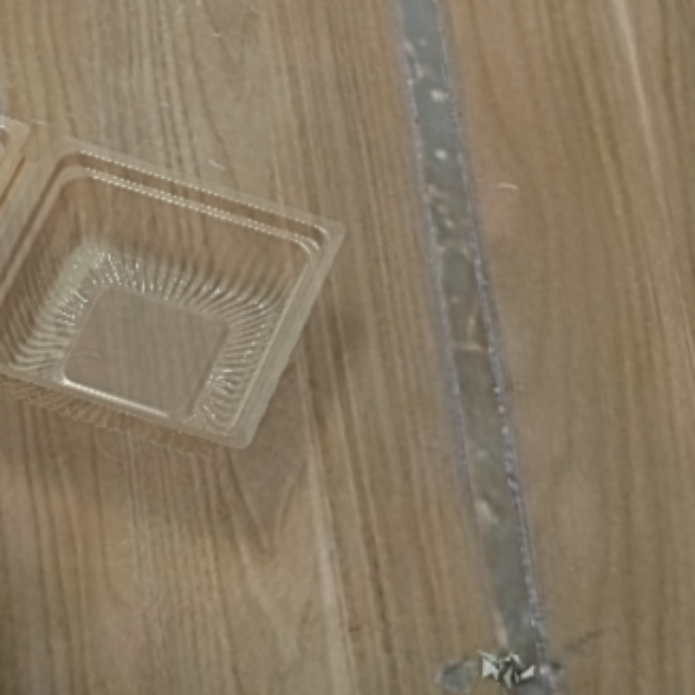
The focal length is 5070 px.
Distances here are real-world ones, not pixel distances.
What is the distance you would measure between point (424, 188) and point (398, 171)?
15 millimetres

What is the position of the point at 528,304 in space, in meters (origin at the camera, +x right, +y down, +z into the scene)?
(0.080, -0.019, 2.261)

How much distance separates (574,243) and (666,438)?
118 mm

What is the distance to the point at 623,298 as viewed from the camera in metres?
2.270

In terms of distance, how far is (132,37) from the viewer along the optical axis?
234.5 cm

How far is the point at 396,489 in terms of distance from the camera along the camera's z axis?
2.181 m

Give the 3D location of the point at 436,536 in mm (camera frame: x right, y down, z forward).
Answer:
(38, 81, 2166)

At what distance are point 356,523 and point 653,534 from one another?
0.129m

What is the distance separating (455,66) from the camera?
2.355 m

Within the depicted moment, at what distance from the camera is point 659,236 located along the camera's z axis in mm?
2298

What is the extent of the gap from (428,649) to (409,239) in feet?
0.765

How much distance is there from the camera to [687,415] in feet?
7.311

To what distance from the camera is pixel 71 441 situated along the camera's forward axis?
7.147 ft

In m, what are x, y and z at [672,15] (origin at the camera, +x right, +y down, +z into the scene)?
(0.153, -0.156, 2.394)

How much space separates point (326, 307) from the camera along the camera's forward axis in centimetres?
224.7

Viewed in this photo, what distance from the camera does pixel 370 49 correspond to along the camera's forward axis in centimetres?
235.7
